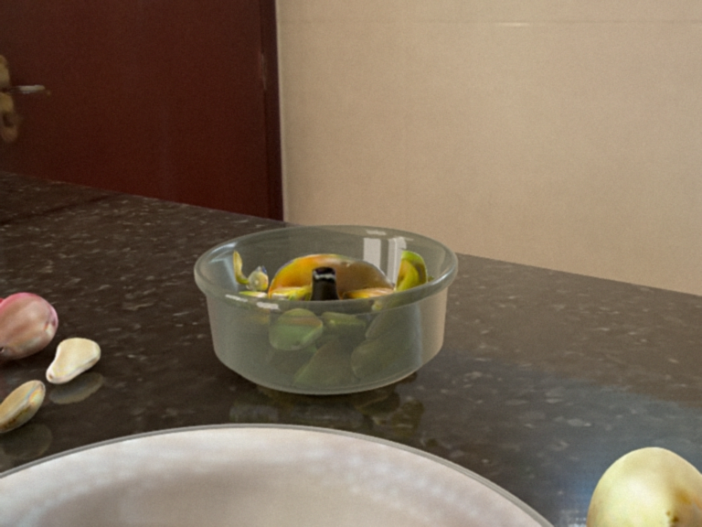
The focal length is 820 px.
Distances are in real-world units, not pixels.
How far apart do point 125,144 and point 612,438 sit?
5.808ft

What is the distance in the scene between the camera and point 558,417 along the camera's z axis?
14.82 inches

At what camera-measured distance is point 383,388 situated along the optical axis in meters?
0.409

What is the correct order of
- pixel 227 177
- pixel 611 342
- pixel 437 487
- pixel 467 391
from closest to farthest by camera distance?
pixel 437 487
pixel 467 391
pixel 611 342
pixel 227 177

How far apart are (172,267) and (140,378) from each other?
0.188 m

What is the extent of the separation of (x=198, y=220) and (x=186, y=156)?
144.6 centimetres

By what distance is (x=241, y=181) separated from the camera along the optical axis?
2.312 m

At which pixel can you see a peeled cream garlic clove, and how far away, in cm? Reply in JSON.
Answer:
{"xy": [63, 371], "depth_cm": 41.7}

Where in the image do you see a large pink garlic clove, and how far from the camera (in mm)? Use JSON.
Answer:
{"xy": [30, 334], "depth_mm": 439}

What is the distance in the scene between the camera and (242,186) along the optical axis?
2.318 m

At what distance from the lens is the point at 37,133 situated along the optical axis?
1.768 meters

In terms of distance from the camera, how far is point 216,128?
2198mm

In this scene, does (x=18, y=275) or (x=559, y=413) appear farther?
(x=18, y=275)

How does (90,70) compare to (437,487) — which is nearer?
(437,487)

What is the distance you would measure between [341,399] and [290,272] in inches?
3.96

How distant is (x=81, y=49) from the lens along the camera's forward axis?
1.825 metres

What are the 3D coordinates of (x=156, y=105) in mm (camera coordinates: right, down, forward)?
(-476, -387, 2022)

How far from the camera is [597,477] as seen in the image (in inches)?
12.96

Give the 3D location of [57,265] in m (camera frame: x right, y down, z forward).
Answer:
(-0.219, 0.002, 0.614)
